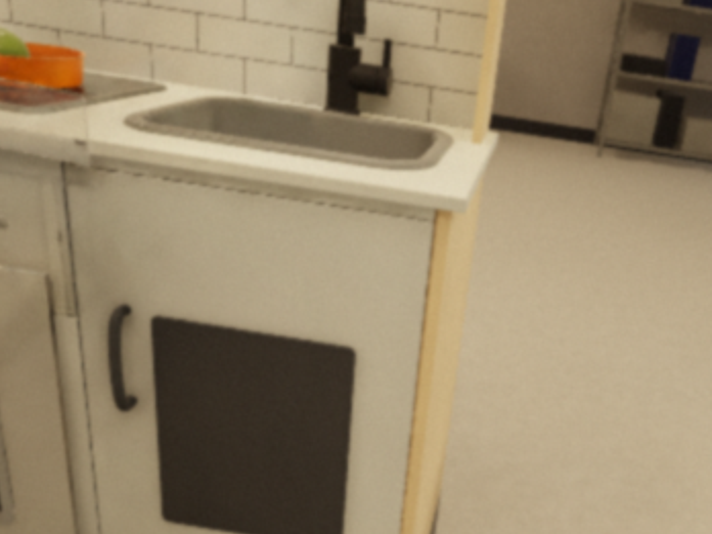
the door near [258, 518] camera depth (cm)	60.5
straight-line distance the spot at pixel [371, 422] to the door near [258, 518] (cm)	14.3
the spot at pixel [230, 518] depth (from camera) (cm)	61.2
